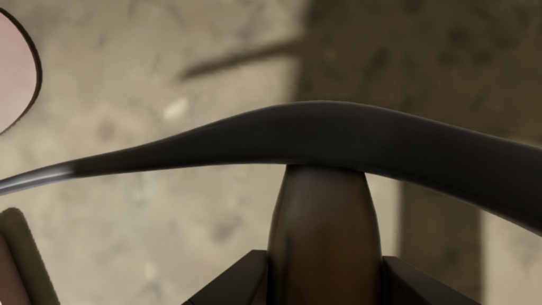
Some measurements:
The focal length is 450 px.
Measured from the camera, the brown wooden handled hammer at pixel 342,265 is 95 millimetres away.
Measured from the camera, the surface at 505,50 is 191 millimetres away.
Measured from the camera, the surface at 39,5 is 194 millimetres away.
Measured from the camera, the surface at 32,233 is 192 millimetres away.
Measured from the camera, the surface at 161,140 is 101 millimetres away.
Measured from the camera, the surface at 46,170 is 101 millimetres away.
